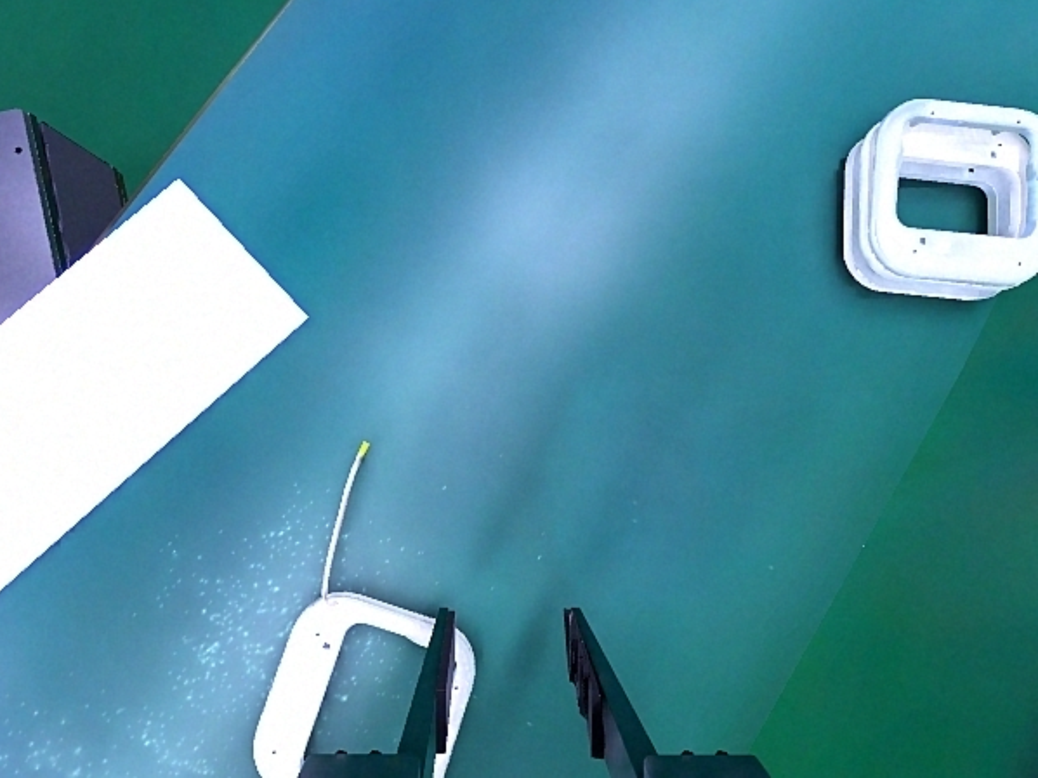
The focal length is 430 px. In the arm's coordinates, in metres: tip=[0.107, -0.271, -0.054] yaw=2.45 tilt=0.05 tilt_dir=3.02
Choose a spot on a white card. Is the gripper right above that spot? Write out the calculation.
White card: at (105, 405)
Going straight down, the gripper lands at: (501, 588)
Error right in the picture ~ -0.199 m
Error up in the picture ~ 0.093 m
Picture right, in the arm's axes = (cos(yaw), sin(yaw)) = (cos(2.45), sin(2.45)) = (-0.770, 0.638)
Picture up, in the arm's axes = (-sin(yaw), cos(yaw)) = (-0.638, -0.770)
Move = error right * picture right + error up * picture up = -0.199 * (-0.770, 0.638) + 0.093 * (-0.638, -0.770) = (0.094, -0.199) m
Goal = tip + move = (0.107, -0.271) + (0.094, -0.199) = (0.201, -0.470) m
Distance to move = sqrt(0.094**2 + (-0.199)**2) = 0.220 m
Lined up (within 0.02 m)? 0.220 >= 0.02, so no
